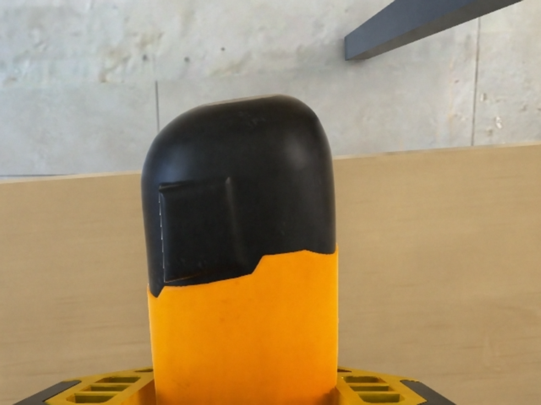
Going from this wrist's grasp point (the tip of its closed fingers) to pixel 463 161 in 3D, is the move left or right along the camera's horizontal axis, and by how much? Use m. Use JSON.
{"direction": "right", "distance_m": 0.107}

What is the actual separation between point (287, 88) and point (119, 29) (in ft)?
1.06

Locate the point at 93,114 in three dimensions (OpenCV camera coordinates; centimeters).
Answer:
(-33.1, -16.5, 101.2)

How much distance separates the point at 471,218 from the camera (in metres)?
0.28

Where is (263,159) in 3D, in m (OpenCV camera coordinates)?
(-0.002, -0.009, 0.119)

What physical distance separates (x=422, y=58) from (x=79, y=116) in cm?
64.9

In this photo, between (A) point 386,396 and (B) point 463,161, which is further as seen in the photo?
(B) point 463,161

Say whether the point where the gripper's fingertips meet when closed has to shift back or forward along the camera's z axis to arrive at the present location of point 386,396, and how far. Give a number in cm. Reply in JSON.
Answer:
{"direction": "back", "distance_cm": 4.6}

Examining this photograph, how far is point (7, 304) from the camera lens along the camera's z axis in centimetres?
28.3

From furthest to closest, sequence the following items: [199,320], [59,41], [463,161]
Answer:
[59,41] → [463,161] → [199,320]

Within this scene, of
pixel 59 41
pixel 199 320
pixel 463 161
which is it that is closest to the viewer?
pixel 199 320

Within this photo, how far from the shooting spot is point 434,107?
1027mm

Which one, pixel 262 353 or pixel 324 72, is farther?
pixel 324 72

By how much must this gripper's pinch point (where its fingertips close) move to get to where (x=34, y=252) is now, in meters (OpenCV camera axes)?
(-0.113, -0.035, 0.094)

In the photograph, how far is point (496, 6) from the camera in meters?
0.44

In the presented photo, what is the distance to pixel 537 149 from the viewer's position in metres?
0.28

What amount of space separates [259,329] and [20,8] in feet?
3.38

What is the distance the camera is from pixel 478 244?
284 millimetres

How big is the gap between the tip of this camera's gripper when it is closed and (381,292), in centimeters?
12.4

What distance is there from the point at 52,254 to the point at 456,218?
210 mm

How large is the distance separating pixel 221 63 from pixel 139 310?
2.565 feet

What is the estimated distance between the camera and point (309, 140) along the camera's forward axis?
12.4cm

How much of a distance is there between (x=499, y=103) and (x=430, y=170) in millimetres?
850

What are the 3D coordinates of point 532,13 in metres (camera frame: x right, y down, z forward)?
(0.485, -0.349, 1.000)

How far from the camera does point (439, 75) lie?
1.02 m

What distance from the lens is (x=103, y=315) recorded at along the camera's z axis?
0.28 m

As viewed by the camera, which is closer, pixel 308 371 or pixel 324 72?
pixel 308 371
